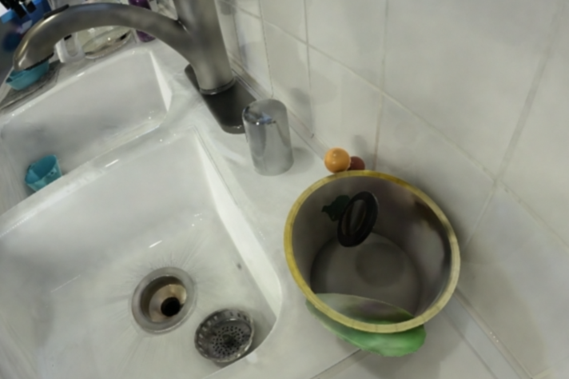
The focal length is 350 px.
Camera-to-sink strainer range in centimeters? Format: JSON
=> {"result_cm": 44.7}
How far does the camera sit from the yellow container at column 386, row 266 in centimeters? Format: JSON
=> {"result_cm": 28.1}
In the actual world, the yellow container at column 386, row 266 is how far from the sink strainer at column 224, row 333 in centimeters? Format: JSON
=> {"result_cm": 26.5}
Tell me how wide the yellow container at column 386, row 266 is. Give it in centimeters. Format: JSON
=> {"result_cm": 12.1}
